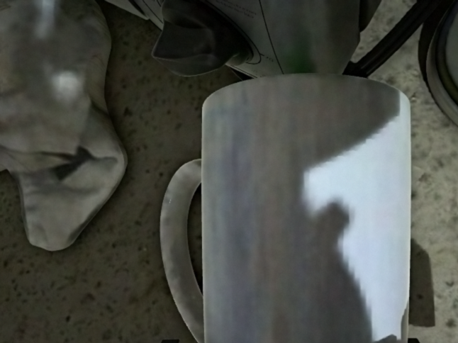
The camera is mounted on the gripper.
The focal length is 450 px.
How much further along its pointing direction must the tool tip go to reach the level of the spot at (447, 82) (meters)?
about 0.039 m

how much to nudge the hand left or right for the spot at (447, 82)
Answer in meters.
0.072 m to the right

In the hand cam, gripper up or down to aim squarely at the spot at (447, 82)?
up

